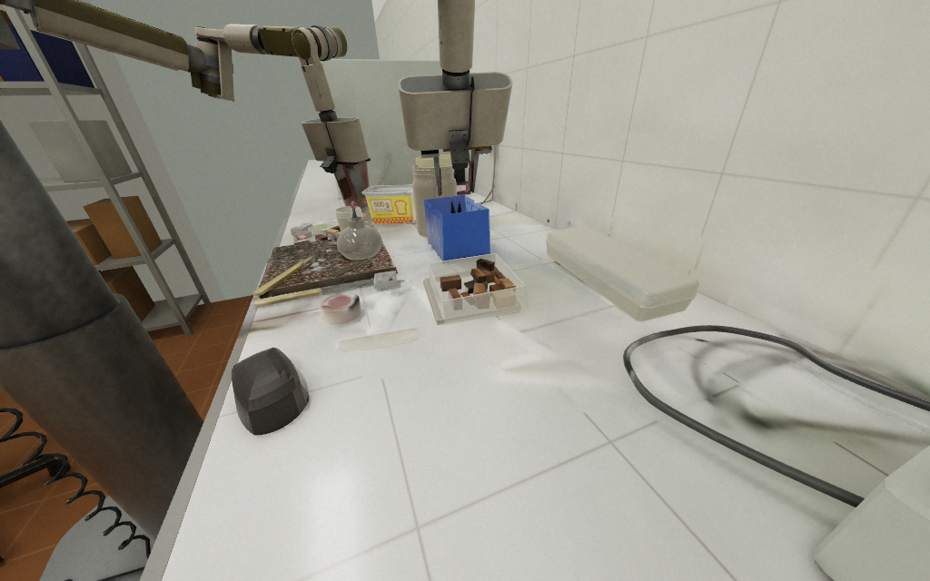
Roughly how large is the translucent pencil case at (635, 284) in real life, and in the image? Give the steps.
Real size ≈ 24.2 cm
Edges: (545, 241), (686, 309)
Size in pixels = √((686 − 545)² + (309 − 241)²) = 157 px
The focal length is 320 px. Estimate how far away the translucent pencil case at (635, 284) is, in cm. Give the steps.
Distance from the camera = focal length × real size / size in pixels = 320 × 24.2 / 157 = 49.3 cm
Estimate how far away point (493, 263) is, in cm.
49.3
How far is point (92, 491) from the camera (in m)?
0.595
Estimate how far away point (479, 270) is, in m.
0.480
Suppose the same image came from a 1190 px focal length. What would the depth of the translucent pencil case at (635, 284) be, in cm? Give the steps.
Distance from the camera = focal length × real size / size in pixels = 1190 × 24.2 / 157 = 183.4 cm
